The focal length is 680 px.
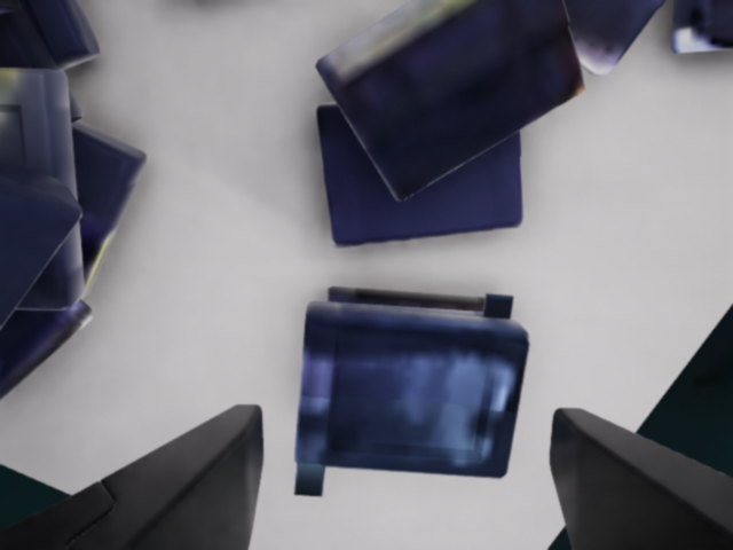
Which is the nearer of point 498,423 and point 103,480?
point 103,480

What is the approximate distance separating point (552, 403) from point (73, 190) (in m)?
0.135

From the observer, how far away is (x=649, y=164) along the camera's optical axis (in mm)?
173

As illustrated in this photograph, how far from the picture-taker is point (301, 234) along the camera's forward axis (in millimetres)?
175

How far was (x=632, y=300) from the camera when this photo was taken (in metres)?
0.183

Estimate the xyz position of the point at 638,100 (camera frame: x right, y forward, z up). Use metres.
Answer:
(0.068, 0.169, 0.043)

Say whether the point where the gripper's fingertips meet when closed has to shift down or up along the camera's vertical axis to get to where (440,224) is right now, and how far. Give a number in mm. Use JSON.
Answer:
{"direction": "up", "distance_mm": 39}

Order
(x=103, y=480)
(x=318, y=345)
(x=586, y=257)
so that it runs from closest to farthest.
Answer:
(x=103, y=480), (x=318, y=345), (x=586, y=257)

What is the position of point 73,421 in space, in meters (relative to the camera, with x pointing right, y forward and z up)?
(-0.081, 0.186, -0.040)

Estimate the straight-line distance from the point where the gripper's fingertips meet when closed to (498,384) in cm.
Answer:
3.8

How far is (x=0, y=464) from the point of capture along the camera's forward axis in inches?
7.55

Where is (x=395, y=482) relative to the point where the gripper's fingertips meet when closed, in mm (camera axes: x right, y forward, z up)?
(2, 86, -33)

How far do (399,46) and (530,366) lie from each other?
0.327 ft

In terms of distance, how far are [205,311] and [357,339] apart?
0.188 ft

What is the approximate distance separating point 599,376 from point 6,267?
0.149m

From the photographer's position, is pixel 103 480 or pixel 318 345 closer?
pixel 103 480

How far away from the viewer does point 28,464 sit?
18.9cm

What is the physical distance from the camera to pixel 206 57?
0.162 metres

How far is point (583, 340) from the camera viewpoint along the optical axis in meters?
0.186

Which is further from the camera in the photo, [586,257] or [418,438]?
[586,257]

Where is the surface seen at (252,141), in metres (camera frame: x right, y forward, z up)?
(-0.028, 0.168, 0.033)

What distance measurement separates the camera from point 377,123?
0.132 meters

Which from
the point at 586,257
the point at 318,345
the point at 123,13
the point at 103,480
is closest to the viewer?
the point at 103,480

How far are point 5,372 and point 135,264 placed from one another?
0.040 meters

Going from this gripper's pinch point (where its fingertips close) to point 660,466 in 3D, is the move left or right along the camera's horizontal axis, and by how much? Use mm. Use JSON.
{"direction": "right", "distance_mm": 29}

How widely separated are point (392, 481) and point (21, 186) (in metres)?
0.128

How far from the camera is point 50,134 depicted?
12.7 centimetres
